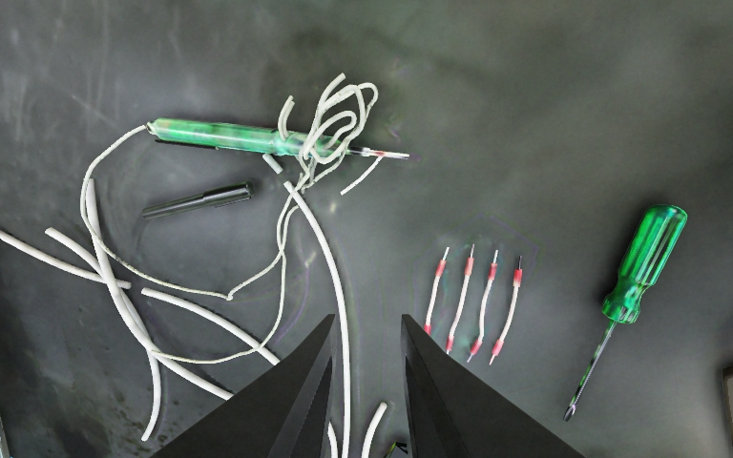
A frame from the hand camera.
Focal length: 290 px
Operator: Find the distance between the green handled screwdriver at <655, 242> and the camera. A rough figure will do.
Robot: 15 centimetres from the camera.
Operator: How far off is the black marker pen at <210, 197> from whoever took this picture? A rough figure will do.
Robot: Around 18 centimetres.
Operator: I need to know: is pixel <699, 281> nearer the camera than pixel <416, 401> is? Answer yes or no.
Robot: No
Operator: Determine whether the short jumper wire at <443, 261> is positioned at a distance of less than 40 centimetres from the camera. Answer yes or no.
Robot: Yes
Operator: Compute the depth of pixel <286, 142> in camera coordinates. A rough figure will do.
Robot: About 16 centimetres from the camera.
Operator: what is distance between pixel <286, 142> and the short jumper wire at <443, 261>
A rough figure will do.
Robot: Roughly 11 centimetres.
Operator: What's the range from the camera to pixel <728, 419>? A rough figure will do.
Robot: The camera is 18 centimetres from pixel <728, 419>.
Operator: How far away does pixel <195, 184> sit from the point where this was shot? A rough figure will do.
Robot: Roughly 19 centimetres.
